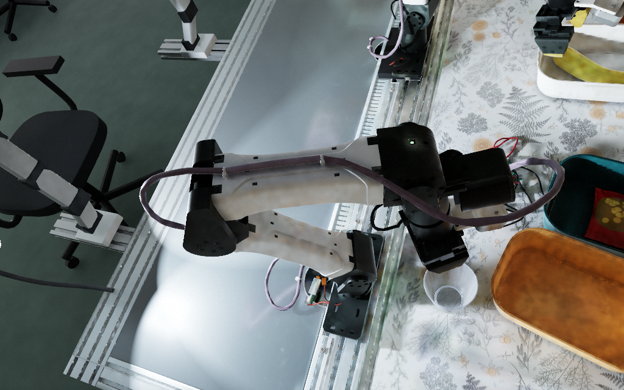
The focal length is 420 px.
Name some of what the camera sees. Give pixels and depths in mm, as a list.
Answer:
- white plastic box [556,83]: 837 mm
- orange plastic box [587,287]: 694 mm

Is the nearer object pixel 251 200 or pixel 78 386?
pixel 251 200

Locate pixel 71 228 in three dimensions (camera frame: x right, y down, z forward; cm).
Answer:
(-60.5, 8.4, 105.3)

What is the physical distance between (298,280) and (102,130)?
4.270ft

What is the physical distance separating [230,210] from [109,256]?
1765 mm

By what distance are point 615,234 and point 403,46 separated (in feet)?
1.964

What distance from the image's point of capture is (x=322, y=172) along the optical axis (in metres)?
0.432

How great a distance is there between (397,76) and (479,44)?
0.216m

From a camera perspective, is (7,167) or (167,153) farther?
(167,153)

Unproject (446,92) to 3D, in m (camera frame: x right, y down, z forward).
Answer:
(0.309, -0.234, 0.961)

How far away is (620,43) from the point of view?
87.8 centimetres

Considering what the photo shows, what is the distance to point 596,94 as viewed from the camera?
83.1 centimetres

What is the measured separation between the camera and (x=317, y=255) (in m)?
0.595

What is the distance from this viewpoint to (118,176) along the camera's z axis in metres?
2.202

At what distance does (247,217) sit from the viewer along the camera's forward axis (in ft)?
1.735

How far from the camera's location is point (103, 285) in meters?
1.893

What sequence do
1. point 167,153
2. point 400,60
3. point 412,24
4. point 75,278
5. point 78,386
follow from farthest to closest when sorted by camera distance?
point 167,153
point 75,278
point 78,386
point 400,60
point 412,24

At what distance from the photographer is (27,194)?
1598 mm
